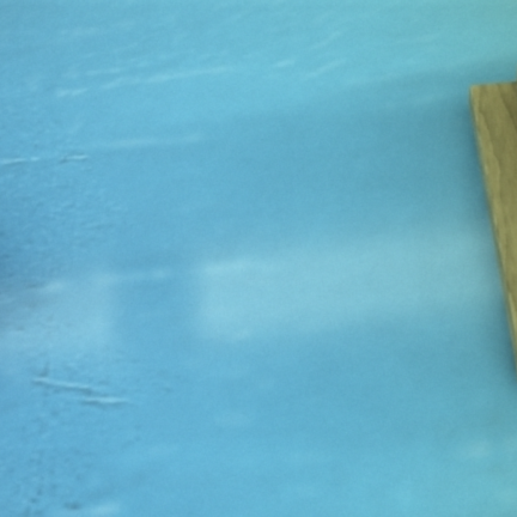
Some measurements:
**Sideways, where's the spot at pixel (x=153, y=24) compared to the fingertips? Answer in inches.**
0.6 inches to the left

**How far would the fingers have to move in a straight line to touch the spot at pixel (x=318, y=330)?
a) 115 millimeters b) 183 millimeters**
a

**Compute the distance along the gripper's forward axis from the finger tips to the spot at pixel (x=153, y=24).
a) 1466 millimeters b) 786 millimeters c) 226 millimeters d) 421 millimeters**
c

